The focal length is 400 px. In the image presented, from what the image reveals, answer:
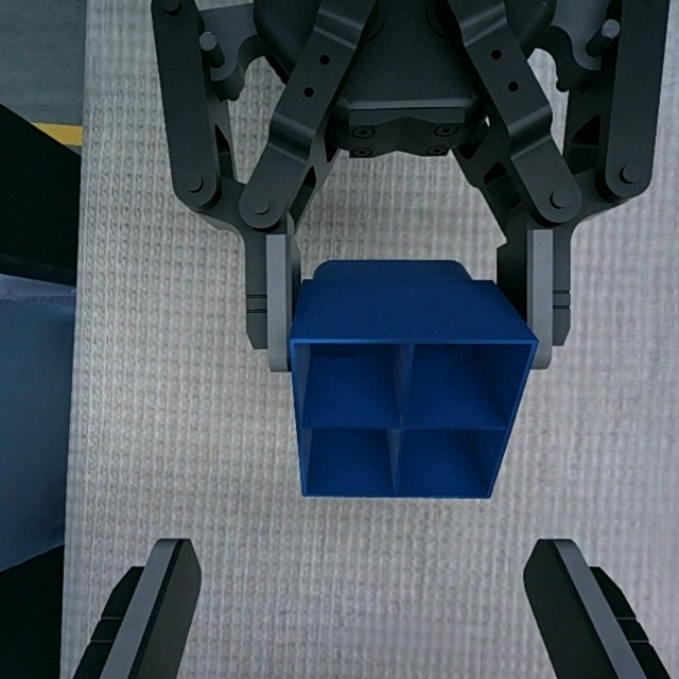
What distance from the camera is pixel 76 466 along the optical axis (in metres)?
0.28

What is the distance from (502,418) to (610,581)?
0.04 metres

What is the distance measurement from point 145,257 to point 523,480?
0.31 m

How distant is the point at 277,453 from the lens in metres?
0.28

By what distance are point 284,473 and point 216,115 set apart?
9.21 inches

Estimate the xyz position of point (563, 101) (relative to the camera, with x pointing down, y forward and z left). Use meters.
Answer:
(-0.166, 0.276, -0.156)

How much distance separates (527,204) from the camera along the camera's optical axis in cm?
10.7

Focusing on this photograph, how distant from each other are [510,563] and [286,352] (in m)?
0.27

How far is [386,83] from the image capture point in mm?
106

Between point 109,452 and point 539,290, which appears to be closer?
point 539,290

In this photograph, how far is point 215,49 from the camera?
0.351 ft

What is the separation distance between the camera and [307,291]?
0.12 meters

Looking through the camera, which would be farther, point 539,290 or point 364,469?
point 364,469

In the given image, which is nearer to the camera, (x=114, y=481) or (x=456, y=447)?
(x=456, y=447)

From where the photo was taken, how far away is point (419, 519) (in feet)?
0.93

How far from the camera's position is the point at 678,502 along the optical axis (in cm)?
27.8

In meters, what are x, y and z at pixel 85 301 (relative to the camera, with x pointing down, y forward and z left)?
(-0.027, 0.283, 0.181)

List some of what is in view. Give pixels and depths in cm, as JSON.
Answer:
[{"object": "blue brick", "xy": [373, 345], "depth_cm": 14.3}]
